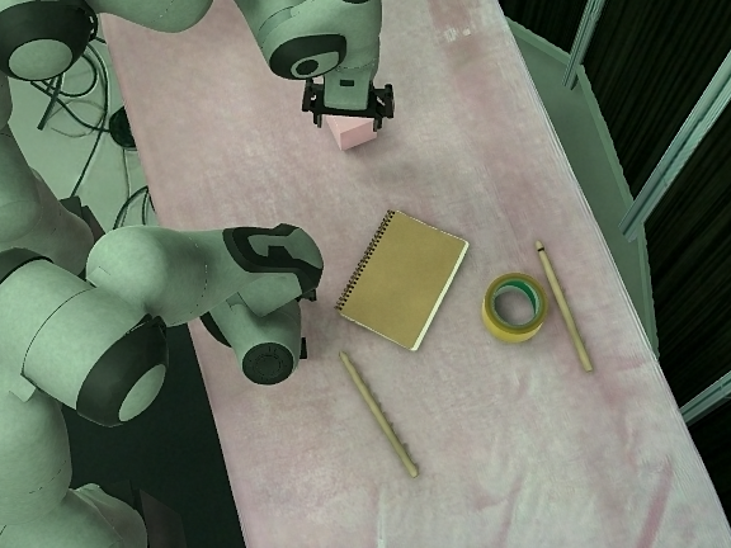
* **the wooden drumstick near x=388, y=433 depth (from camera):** 5 ft
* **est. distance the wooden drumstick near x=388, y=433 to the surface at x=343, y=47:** 2 ft
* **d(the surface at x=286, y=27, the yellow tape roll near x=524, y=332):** 2 ft
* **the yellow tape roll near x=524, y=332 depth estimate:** 5 ft
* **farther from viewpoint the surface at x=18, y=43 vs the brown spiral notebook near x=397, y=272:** the brown spiral notebook near x=397, y=272
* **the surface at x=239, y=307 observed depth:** 4 ft
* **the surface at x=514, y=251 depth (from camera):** 5 ft
